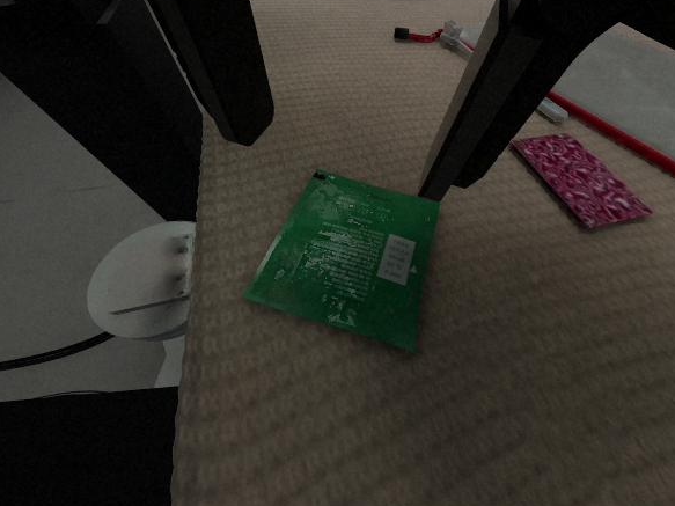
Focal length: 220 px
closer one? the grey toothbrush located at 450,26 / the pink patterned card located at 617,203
The pink patterned card.
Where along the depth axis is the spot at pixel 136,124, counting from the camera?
Approx. 352 mm.
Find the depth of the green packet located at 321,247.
Approx. 121 mm.
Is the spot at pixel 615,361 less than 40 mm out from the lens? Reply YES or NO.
NO.
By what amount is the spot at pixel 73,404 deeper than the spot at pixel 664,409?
Approx. 73 mm.
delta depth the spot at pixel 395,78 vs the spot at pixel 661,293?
Approx. 109 mm.
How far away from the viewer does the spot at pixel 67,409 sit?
Approx. 157 mm.
